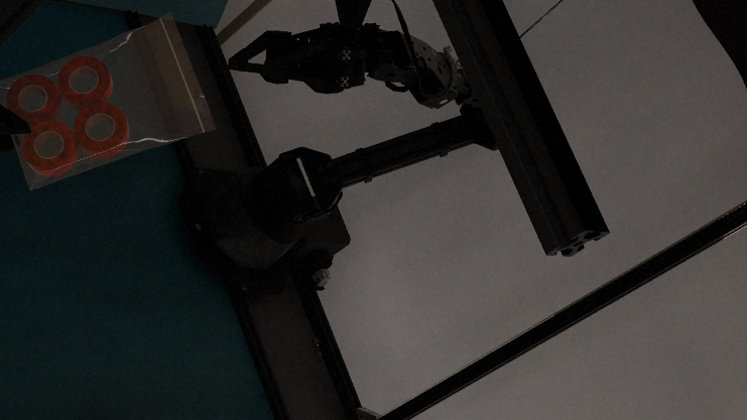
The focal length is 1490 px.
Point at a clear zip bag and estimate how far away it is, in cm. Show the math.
Position in the image: (80, 121)
Edge pixels: (29, 126), (193, 70)
Apparent size = √((193 − 29)² + (126 − 70)²) = 173 px
Physical size ≈ 19.2 cm
Distance = focal length × physical size ÷ apparent size = 1490 × 19.2 ÷ 173 = 165.4 cm
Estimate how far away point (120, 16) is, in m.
2.25
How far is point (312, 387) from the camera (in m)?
2.16
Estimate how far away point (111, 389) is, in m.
1.88
